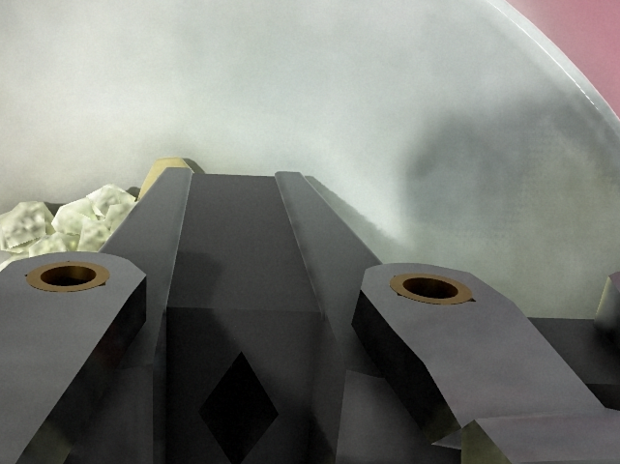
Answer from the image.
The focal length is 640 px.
### You're looking through the wrist camera. How would you move to aim straight at the spot at pixel 593,20?
[1] 59 millimeters to the right; 35 millimeters up
[2] 59 millimeters to the right; 35 millimeters down
[3] 59 millimeters to the left; 35 millimeters up
[4] 59 millimeters to the left; 35 millimeters down
[1]

### The gripper must shift which way to line up with the spot at pixel 344,186, left or right?
[1] left
[2] right
[2]

### If I'm looking through this camera, how far away is the spot at pixel 593,20?
[1] 53 millimeters
[2] 103 millimeters
[2]

### How much higher or lower than the tool line is the spot at pixel 344,186, as seen by the wrist camera?
7 millimeters up

